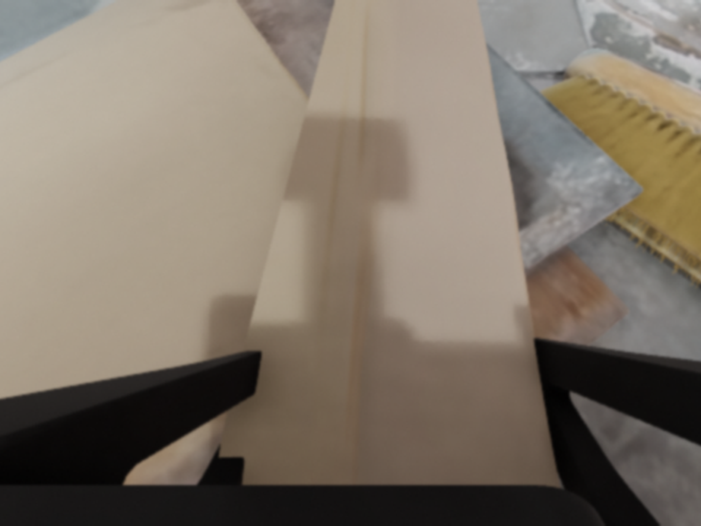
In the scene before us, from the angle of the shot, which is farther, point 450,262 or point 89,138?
point 89,138

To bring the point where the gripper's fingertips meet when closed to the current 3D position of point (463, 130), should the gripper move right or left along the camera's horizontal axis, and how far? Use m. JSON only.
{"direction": "right", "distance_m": 0.027}

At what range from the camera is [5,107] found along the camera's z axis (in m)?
0.224

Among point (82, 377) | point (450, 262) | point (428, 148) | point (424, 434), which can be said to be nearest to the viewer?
point (424, 434)

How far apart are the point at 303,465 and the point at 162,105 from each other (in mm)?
198

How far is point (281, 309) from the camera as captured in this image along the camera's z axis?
0.336 feet

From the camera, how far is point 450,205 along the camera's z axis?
0.392ft

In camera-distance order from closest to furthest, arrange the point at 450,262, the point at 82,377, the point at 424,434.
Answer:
the point at 424,434 → the point at 450,262 → the point at 82,377

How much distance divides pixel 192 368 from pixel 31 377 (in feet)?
0.466

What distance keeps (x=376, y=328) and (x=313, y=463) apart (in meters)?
0.036

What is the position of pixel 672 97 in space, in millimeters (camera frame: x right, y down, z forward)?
(189, -97, 202)

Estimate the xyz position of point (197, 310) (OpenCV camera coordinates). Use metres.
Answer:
(-0.064, 0.020, 0.164)

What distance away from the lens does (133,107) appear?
0.211 meters

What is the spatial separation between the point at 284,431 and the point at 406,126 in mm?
110

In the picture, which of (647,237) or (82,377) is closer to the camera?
(82,377)

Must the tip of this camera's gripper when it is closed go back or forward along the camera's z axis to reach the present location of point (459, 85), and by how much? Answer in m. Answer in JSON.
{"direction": "forward", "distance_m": 0.040}

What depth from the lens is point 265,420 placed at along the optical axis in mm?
89

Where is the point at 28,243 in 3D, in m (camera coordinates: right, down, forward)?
(-0.150, -0.009, 0.190)

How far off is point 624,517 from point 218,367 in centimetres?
8.3

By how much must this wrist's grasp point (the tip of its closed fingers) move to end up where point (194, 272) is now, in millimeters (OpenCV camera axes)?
(-82, -25, 64)

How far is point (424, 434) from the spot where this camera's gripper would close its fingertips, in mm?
22

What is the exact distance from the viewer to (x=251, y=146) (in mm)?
190

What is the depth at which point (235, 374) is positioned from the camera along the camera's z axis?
0.268 ft

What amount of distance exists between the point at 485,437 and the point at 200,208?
0.155 m

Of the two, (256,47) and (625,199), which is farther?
(256,47)

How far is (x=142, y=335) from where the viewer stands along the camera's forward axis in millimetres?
165

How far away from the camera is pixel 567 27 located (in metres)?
0.258
